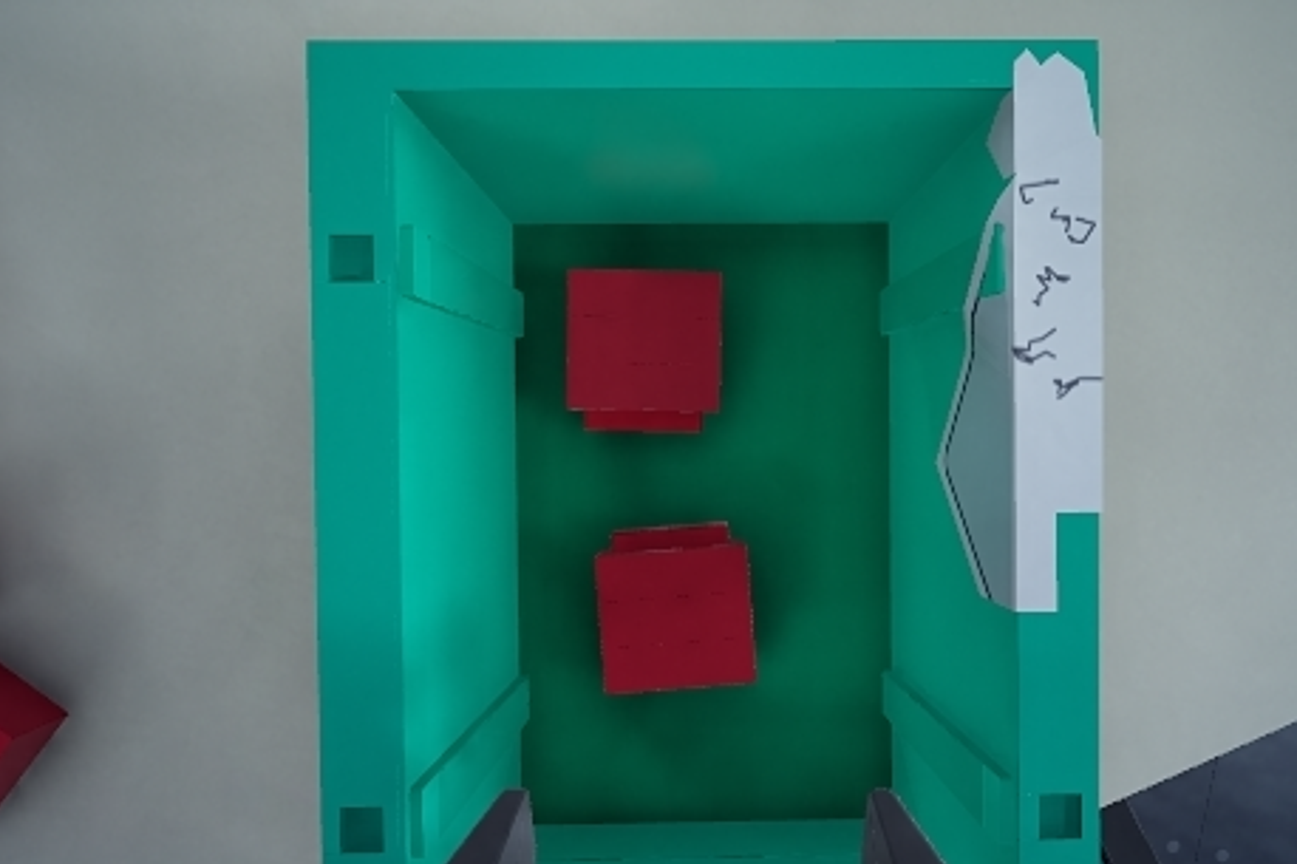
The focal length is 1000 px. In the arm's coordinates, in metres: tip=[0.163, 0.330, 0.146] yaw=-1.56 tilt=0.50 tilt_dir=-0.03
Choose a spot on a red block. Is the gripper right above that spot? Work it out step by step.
Red block: pixel (644, 332)
Where the gripper would land: (695, 680)
Gap right in the image ≈ -0.011 m
Gap up in the image ≈ 0.072 m
Image right, in the arm's axes = (cos(yaw), sin(yaw)) = (cos(-1.56), sin(-1.56)) = (0.011, -1.000)
Image up, in the arm's axes = (-sin(yaw), cos(yaw)) = (1.000, 0.011)
Move = gap right × image right + gap up × image up = -0.011 × (0.011, -1.000) + 0.072 × (1.000, 0.011) = (0.072, 0.012) m
Goal = tip + move = (0.163, 0.330) + (0.072, 0.012) = (0.235, 0.342) m
Length of the move = √(0.072² + 0.012²) = 0.073 m
Lined up (within 0.02 m)? 0.073 ≥ 0.02, so no
